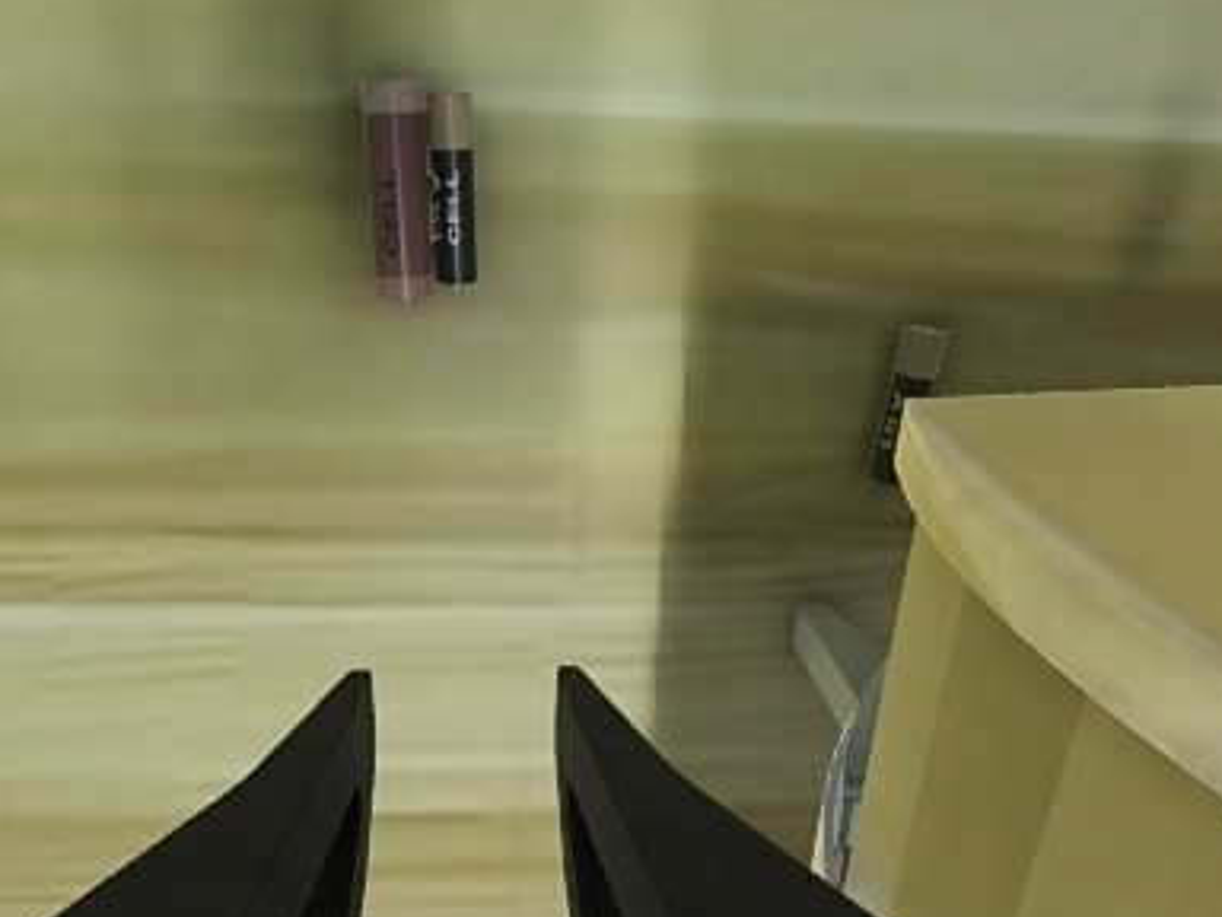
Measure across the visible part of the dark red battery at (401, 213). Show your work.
Real size ≈ 4.9 cm
Edges: (391, 79), (408, 302)
Size in pixels = √((408 - 391)² + (302 - 79)²) = 224 px
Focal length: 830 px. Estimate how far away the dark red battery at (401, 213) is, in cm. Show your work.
Distance from the camera = focal length × real size / size in pixels = 830 × 4.9 / 224 = 18.2 cm
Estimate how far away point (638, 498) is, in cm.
24.0
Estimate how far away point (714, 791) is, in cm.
28.4
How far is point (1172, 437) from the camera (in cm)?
11.6
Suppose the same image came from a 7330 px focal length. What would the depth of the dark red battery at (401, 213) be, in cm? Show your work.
Distance from the camera = focal length × real size / size in pixels = 7330 × 4.9 / 224 = 160.3 cm
